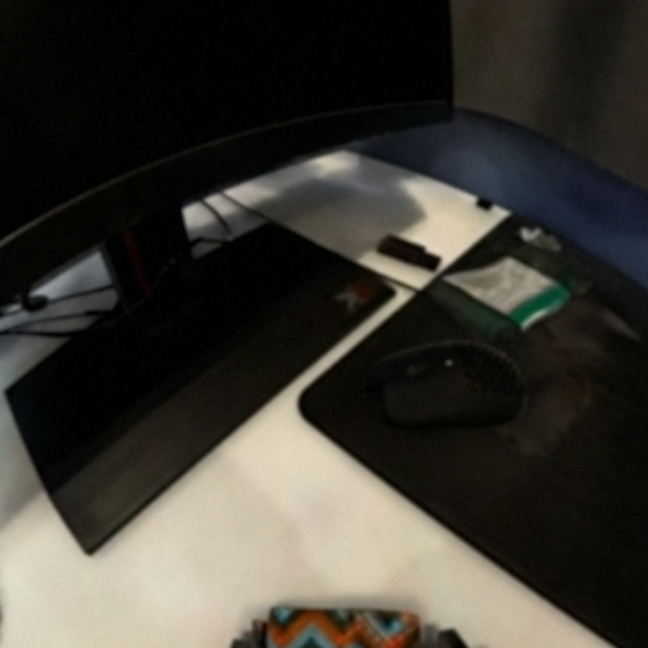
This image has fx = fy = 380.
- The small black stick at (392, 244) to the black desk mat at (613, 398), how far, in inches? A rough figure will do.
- roughly 10 in
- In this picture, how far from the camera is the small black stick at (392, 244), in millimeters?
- roughly 363 mm
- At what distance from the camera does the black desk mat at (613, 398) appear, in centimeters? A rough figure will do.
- roughly 25 cm
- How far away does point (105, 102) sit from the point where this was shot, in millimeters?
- roughly 117 mm
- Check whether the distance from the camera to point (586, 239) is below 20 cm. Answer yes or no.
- no
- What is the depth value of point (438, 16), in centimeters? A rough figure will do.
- roughly 25 cm
